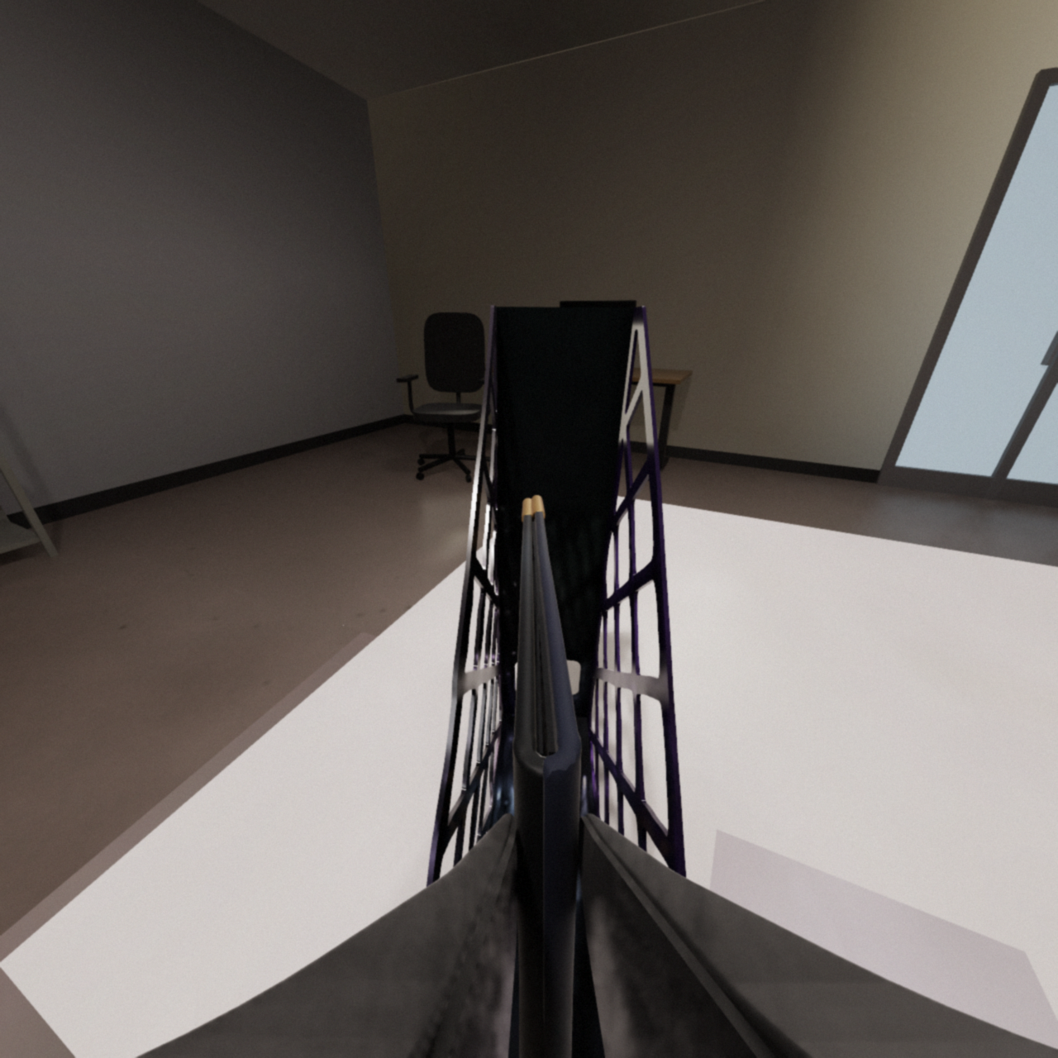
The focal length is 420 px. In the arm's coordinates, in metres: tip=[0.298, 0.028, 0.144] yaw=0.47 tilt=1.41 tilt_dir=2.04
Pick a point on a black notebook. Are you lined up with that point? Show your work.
Black notebook: at (542, 654)
Spot straight below the gripper: (537, 1003)
Error right in the image ≈ 0.000 m
Error up in the image ≈ 0.026 m
Image right, in the arm's axes = (cos(yaw), sin(yaw)) = (cos(0.47), sin(0.47)) = (0.892, 0.453)
Image up, in the arm's axes = (-sin(yaw), cos(yaw)) = (-0.453, 0.892)
Move = error right * image right + error up * image up = 0.000 * (0.892, 0.453) + 0.026 * (-0.453, 0.892) = (-0.012, 0.023) m
Target = tip + move = (0.298, 0.028) + (-0.012, 0.023) = (0.286, 0.051) m
Distance to move = sqrt((-0.012)^2 + 0.023^2) = 0.026 m
Lined up (within 0.02 m)? 0.026 >= 0.02, so no
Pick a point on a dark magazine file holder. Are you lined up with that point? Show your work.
Dark magazine file holder: at (572, 412)
Spot straight below the gripper: (537, 1003)
Error right in the image ≈ 0.021 m
Error up in the image ≈ 0.194 m
Image right, in the arm's axes = (cos(yaw), sin(yaw)) = (cos(0.47), sin(0.47)) = (0.892, 0.453)
Image up, in the arm's axes = (-sin(yaw), cos(yaw)) = (-0.453, 0.892)
Move = error right * image right + error up * image up = 0.021 * (0.892, 0.453) + 0.194 * (-0.453, 0.892) = (-0.069, 0.183) m
Target = tip + move = (0.298, 0.028) + (-0.069, 0.183) = (0.229, 0.211) m
Distance to move = sqrt((-0.069)^2 + 0.183^2) = 0.196 m
Lined up (within 0.02 m)? 0.196 >= 0.02, so no
